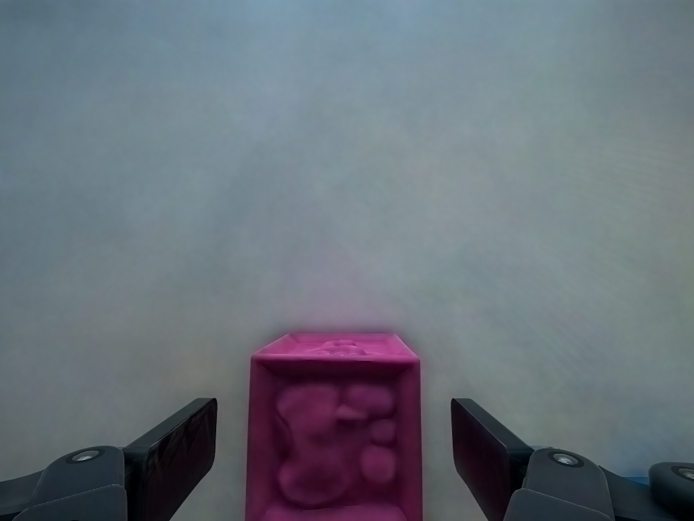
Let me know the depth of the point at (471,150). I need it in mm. 162 millimeters
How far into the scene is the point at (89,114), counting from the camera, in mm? 165 millimeters
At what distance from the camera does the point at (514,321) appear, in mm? 153 millimeters
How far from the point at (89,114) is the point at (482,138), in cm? 21 centimeters
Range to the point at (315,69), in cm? 17 centimeters
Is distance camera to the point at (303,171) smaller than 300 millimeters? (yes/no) Yes
